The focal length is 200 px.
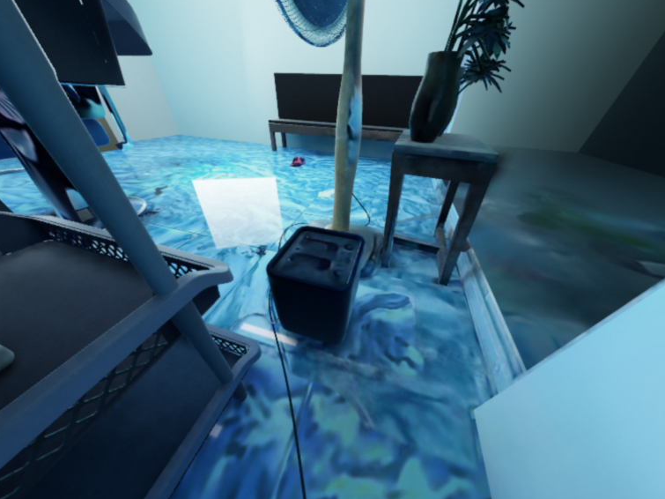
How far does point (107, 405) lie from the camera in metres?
0.230

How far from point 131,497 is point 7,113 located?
112.5cm

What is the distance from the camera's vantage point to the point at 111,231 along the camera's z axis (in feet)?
0.617

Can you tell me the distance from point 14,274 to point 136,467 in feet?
1.413

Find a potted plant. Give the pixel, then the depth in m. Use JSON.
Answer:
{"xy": [436, 75], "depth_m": 0.488}

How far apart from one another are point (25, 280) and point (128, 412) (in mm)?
327

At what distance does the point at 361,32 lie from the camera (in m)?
0.524

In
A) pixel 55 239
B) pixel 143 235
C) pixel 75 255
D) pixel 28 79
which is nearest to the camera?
pixel 28 79

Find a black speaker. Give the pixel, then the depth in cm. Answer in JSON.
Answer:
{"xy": [317, 293], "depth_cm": 43.5}

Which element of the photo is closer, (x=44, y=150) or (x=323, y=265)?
(x=323, y=265)

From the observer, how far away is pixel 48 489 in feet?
1.171

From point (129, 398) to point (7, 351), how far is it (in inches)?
11.49

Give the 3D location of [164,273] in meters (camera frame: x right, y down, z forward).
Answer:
(-0.191, 0.027, 0.233)

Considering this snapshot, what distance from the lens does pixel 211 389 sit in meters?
0.478

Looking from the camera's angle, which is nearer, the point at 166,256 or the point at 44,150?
the point at 166,256

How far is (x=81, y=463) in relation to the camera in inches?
15.03

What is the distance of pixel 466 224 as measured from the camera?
1.986ft

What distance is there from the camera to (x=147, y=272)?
0.221 meters

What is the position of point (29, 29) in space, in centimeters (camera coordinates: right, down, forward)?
(-18.4, -13.6, 12.4)

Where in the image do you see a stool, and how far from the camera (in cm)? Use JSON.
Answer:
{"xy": [445, 155], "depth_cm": 51.8}
